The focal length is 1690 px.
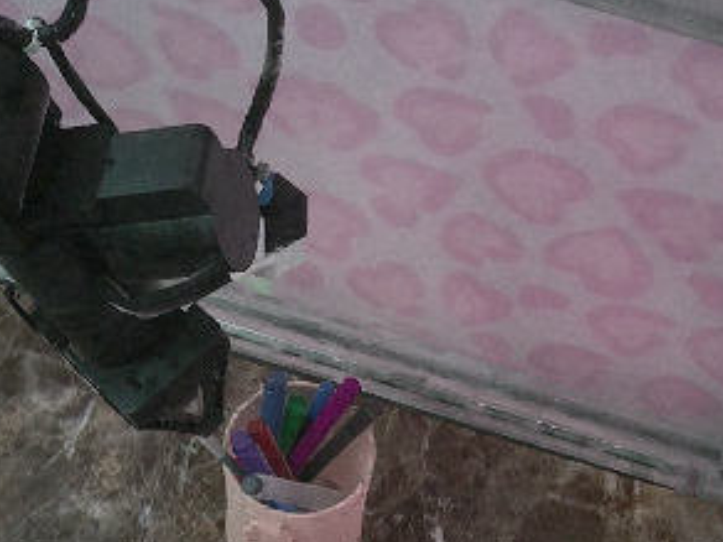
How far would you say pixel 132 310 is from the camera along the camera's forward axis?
787 mm

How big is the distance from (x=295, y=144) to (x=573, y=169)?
19.2 cm

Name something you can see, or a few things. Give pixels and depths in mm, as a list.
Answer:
- light grey marker (290, 493): 1031 mm

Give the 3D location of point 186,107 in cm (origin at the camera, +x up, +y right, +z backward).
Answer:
(10.9, -11.7, -113.6)

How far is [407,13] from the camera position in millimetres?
995

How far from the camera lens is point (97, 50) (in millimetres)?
1118

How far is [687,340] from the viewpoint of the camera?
3.787 ft

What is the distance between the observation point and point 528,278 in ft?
3.808

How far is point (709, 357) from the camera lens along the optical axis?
116.1cm

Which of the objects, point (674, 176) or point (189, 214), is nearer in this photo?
point (189, 214)

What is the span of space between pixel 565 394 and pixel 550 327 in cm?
5.9

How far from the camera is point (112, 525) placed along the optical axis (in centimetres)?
110.6

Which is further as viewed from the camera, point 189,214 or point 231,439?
point 231,439

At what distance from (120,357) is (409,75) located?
0.290 meters

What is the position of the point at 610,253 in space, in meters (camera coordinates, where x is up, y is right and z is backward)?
(0.011, 0.163, -1.109)

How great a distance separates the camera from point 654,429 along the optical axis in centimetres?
121.7

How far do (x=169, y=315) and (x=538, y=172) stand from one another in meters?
0.306
